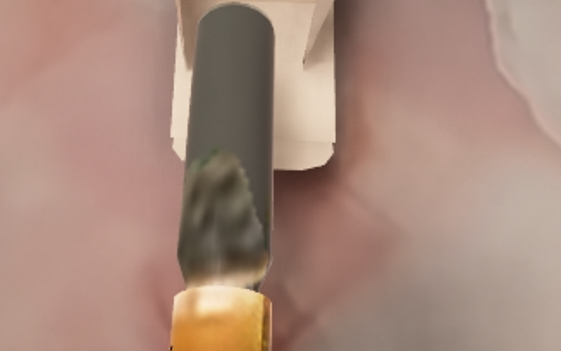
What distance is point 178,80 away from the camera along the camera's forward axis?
166 mm

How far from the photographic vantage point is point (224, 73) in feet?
0.401

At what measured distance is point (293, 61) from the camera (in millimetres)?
170

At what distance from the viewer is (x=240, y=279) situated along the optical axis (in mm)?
105

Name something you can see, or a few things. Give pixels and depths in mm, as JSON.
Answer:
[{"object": "roll-on bottle", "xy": [241, 250], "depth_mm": 106}]

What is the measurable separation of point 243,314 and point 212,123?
3.5cm

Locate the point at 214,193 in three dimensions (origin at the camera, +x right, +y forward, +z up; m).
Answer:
(-0.011, 0.110, -0.003)

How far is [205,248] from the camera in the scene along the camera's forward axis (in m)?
0.105

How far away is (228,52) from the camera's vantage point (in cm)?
12.5

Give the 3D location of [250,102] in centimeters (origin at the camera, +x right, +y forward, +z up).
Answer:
(-0.6, 12.0, 1.3)

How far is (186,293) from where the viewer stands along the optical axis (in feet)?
0.338

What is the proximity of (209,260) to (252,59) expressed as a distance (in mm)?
41

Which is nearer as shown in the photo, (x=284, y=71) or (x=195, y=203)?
(x=195, y=203)

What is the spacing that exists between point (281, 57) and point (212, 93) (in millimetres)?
53

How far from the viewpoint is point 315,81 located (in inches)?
6.63

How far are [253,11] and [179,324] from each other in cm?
6.4

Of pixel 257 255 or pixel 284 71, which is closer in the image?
pixel 257 255
